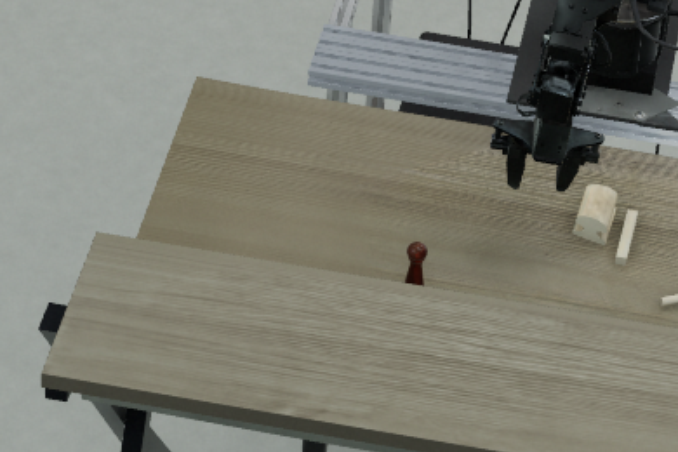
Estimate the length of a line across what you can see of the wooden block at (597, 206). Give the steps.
Actual span: about 5.5 cm
Opposite edges: (588, 239), (604, 186)
Span in pixels = sqrt((604 - 588)^2 + (239 - 186)^2) = 55 px
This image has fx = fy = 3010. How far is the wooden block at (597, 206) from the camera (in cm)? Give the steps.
Distance from the camera = focal length * actual span / span in pixels = 3010 * 5.5 / 55 = 301.0 cm
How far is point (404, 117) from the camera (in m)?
2.955
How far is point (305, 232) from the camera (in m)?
2.815
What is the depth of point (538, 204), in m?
2.877
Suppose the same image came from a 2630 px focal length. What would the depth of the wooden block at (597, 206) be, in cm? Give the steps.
Distance from the camera = focal length * actual span / span in pixels = 2630 * 5.5 / 55 = 263.0 cm
